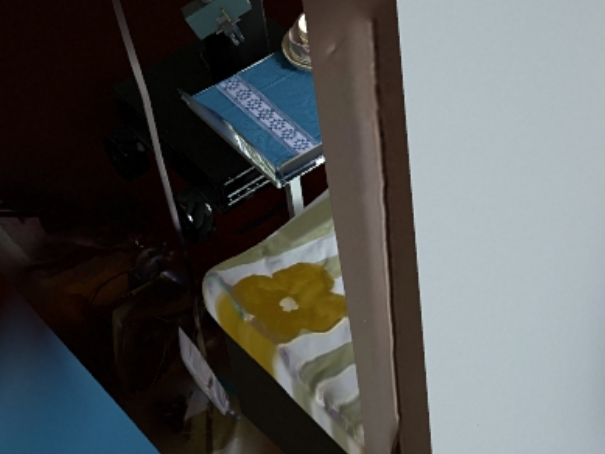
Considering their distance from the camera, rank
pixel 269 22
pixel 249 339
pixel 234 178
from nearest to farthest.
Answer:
pixel 249 339 → pixel 234 178 → pixel 269 22

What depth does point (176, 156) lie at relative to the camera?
474.7 cm

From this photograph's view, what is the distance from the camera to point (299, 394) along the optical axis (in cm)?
377.5

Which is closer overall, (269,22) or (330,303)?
(330,303)

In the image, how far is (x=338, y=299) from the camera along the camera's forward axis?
392.5 centimetres

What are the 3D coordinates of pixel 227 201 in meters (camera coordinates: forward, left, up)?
(4.673, 0.214, 0.074)

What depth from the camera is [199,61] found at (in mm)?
4970

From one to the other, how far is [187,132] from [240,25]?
38.8 cm

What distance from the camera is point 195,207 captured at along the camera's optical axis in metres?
4.743

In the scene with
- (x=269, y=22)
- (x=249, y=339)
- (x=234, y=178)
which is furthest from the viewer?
(x=269, y=22)

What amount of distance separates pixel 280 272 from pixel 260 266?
5.4cm

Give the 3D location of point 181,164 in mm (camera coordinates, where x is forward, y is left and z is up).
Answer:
(4749, 353, 183)

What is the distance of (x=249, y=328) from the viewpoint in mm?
3874

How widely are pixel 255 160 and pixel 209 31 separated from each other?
340 mm

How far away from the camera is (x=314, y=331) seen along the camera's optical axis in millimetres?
3856

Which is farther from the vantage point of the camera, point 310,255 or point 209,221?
point 209,221

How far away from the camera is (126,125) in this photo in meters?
4.989

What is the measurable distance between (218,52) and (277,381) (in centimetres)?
117.5

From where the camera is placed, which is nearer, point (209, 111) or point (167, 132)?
point (209, 111)

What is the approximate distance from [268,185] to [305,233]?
0.666 m

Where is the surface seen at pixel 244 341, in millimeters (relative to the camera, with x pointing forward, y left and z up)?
(3906, 138, -274)

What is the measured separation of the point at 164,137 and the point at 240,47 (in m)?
0.374

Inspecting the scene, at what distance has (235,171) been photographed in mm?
4623
